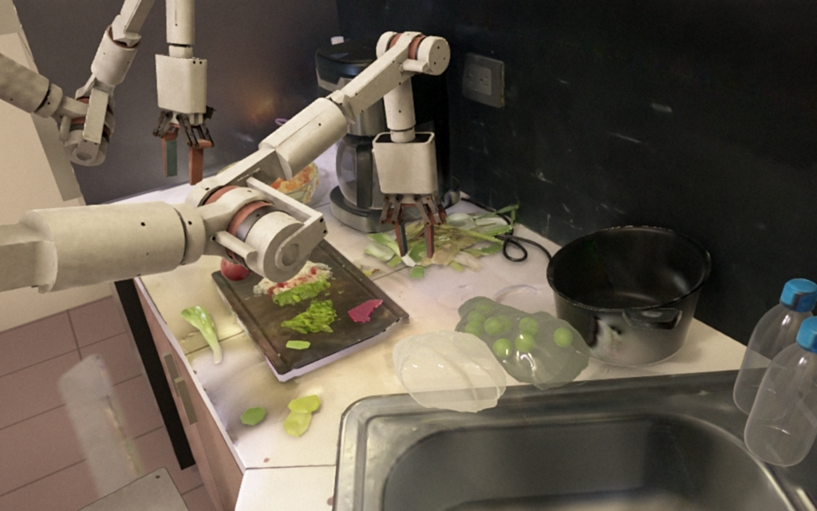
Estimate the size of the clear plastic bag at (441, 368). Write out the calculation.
True size ~ 14.2 cm
Opposite edges: (394, 363), (505, 377)
Apparent size = sqrt((505 - 394)**2 + (377 - 363)**2) = 112 px
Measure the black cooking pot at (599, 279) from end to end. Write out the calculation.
True size ~ 19.4 cm
Opposite edges: (547, 266), (693, 315)
Apparent size = sqrt((693 - 547)**2 + (315 - 266)**2) = 154 px
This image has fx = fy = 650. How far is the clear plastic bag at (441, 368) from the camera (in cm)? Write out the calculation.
Depth = focal length * true size / apparent size = 650 * 14.2 / 112 = 82.4 cm
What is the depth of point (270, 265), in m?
0.627
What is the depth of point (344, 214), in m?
1.225
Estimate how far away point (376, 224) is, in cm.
119.3
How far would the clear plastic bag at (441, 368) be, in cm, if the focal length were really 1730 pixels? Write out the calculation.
Depth = focal length * true size / apparent size = 1730 * 14.2 / 112 = 219.3 cm
